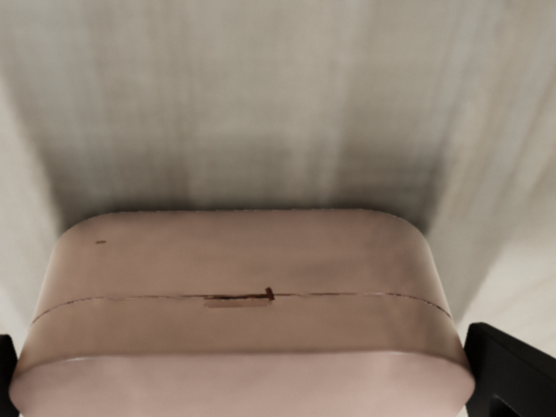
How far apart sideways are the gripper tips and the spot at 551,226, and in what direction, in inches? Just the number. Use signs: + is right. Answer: +2.6
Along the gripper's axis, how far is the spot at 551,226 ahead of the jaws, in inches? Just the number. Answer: 0.7
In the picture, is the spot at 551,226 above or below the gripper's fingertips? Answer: above
